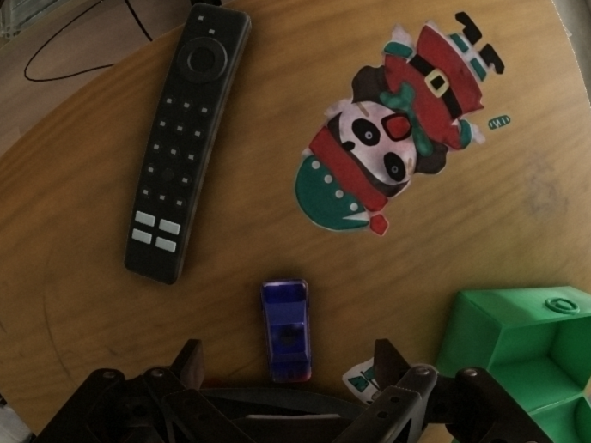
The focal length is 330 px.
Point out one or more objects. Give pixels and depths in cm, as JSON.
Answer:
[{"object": "small blue toy car", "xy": [289, 318], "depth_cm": 17.1}, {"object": "black remote", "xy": [182, 100], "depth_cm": 14.3}]

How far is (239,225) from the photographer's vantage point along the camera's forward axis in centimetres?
17.6

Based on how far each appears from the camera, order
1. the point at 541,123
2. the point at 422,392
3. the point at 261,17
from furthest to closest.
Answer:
the point at 541,123, the point at 261,17, the point at 422,392

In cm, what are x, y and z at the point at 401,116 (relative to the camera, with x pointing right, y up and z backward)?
(5.9, 5.8, -16.8)

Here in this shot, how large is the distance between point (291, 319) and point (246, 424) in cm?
8.9

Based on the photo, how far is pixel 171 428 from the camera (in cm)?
8.2

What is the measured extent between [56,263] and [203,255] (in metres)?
0.11

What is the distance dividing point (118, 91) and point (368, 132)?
142 mm

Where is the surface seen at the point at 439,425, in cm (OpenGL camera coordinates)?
(12.6, -17.7, -22.5)

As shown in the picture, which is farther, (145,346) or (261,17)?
(145,346)

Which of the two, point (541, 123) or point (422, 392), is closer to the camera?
point (422, 392)

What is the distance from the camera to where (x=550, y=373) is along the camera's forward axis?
7.54 inches

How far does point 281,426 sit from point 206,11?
178mm

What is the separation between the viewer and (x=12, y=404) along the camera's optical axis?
7.87 inches

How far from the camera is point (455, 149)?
0.17 meters

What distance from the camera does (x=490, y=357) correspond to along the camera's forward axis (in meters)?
0.14

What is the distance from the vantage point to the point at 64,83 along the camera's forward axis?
0.97m

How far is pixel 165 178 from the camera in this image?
15.1 cm
